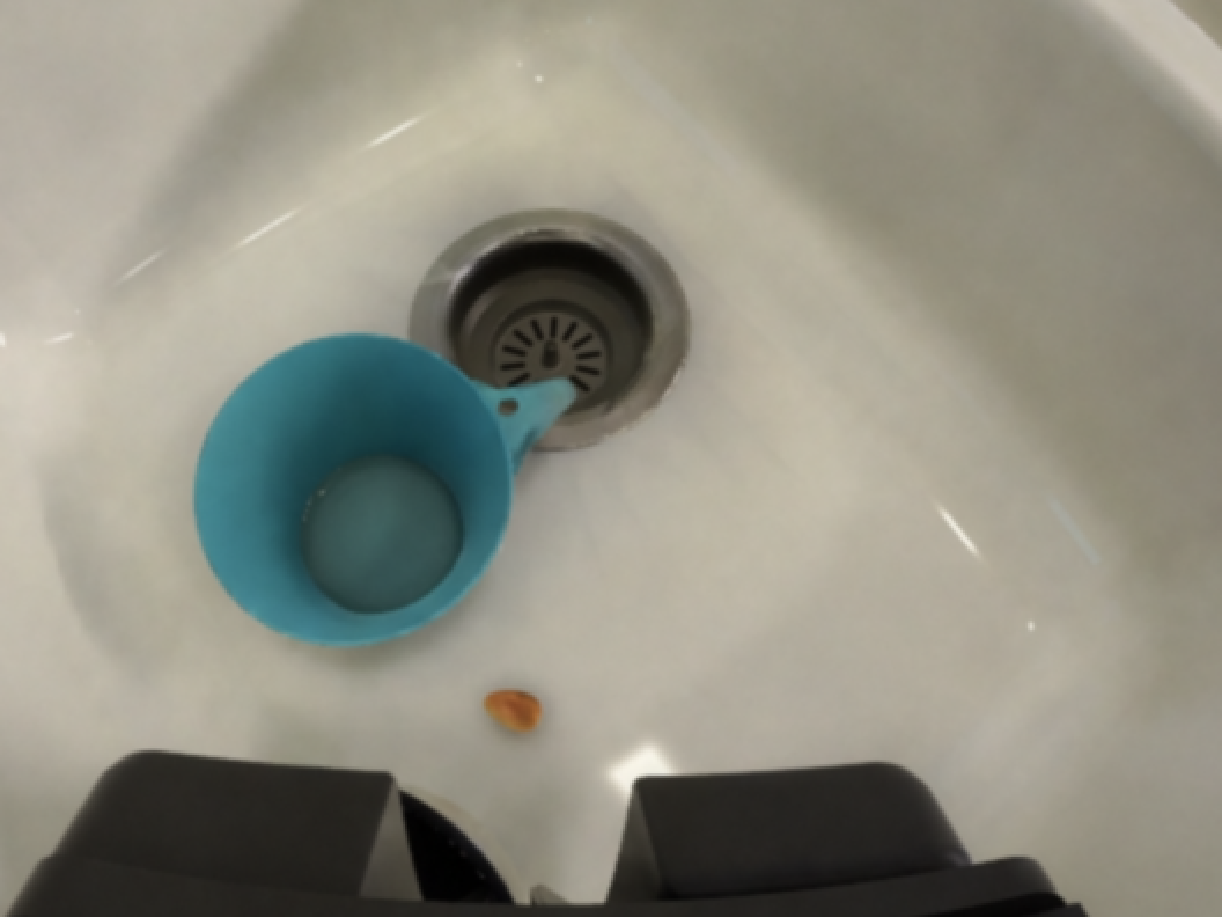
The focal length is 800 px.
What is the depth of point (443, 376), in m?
0.244
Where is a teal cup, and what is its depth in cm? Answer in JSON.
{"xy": [348, 471], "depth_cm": 29.1}
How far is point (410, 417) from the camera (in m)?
0.267
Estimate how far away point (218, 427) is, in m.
0.237
